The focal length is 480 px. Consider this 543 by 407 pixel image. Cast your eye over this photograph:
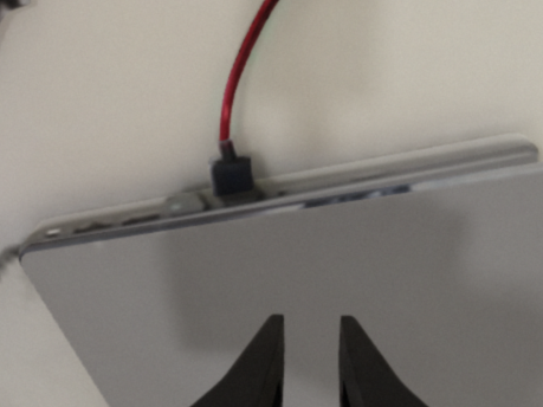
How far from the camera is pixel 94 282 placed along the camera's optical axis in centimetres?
19.2

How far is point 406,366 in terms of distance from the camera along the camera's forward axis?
20.4 cm

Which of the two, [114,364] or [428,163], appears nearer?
[428,163]

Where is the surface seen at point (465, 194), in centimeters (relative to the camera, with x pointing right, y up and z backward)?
(6.6, 0.3, -16.0)

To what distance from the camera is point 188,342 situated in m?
0.205

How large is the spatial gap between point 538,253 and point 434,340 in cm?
5.5

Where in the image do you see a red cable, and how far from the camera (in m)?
(262, 17), 0.165 m

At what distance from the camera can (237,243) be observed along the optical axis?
0.178m

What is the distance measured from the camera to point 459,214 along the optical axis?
16.4 cm

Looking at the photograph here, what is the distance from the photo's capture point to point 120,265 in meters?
0.187

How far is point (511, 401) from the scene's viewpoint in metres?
0.211

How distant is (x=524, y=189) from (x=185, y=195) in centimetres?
12.6

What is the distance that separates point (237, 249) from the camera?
179 millimetres

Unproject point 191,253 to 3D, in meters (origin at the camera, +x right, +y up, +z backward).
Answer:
(-0.030, -0.019, -0.182)

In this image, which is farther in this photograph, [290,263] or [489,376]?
[489,376]

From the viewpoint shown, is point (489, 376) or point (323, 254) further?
point (489, 376)

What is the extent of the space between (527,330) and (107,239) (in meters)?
0.169

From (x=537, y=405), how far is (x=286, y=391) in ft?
0.376
